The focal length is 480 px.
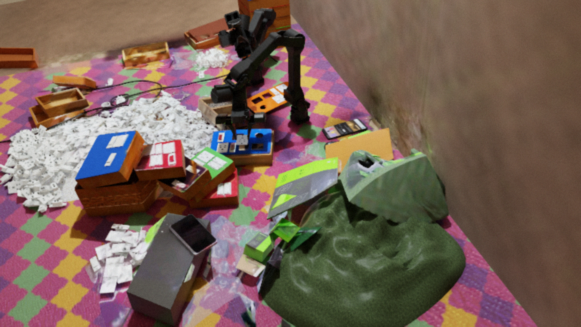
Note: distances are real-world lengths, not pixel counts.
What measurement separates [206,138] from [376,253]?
2.903ft

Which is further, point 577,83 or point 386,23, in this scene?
point 386,23

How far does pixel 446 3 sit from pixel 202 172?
3.022 ft

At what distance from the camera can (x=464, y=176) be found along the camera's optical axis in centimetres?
143.5

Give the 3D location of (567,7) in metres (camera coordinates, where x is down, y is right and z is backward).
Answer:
(-0.301, 0.534, -0.916)

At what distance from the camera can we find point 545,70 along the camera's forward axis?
101.3 cm

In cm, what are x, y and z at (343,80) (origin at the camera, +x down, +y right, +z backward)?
(-39.1, 25.2, -224.4)

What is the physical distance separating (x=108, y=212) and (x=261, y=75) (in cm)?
97.6

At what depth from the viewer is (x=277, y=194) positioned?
1.665 m

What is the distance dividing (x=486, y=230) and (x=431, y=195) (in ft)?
0.653

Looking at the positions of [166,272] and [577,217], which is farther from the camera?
[166,272]

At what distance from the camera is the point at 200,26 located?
2.692 meters

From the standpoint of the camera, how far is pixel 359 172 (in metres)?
1.529

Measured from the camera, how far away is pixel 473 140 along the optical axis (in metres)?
1.339

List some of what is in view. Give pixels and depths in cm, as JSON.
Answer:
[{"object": "wooden box", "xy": [62, 101], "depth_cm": 220.3}, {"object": "grey carton", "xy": [166, 264], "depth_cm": 139.6}]

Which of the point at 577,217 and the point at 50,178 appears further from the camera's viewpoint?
the point at 50,178

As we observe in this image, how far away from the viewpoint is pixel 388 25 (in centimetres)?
165.7

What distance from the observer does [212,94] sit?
1727mm
